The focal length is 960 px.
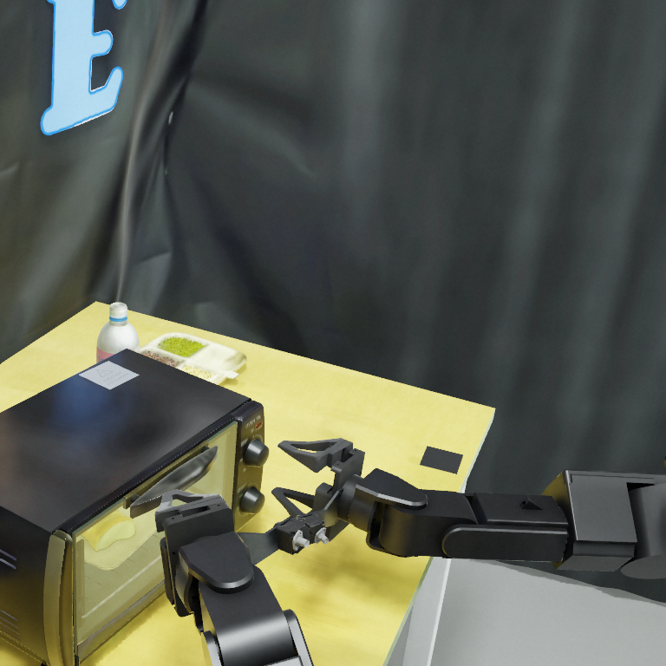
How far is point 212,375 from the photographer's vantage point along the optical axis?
1660 millimetres

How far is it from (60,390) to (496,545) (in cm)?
56.2

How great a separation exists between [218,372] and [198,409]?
1.568 ft

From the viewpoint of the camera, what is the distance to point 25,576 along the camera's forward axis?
0.98m

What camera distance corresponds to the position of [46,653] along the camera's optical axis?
3.323ft

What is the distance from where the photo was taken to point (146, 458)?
1084 mm

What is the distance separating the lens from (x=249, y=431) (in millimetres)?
1206

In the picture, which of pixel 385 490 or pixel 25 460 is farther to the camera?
pixel 385 490

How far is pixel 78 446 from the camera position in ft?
3.58

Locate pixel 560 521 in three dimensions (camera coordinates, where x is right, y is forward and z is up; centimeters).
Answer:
(26.7, 112.9, -22.1)

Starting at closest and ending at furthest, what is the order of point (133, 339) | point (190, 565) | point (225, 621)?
point (225, 621) → point (190, 565) → point (133, 339)

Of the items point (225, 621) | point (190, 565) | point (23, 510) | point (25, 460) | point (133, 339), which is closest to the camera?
point (225, 621)

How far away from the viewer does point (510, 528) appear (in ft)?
3.66

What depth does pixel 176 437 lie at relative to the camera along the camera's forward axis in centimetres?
112.8

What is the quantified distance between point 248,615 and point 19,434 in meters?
0.44

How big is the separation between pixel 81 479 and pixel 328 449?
292 millimetres

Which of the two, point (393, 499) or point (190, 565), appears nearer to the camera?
point (190, 565)

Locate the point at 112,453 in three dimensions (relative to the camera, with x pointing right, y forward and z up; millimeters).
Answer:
(-249, 1084, -136)

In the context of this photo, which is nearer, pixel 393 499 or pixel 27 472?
pixel 27 472

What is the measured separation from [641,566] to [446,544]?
0.25 m

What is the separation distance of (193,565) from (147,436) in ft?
1.01

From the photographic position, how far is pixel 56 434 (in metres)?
1.11

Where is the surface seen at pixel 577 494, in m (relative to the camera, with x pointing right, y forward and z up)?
(0.292, 1.147, -0.193)
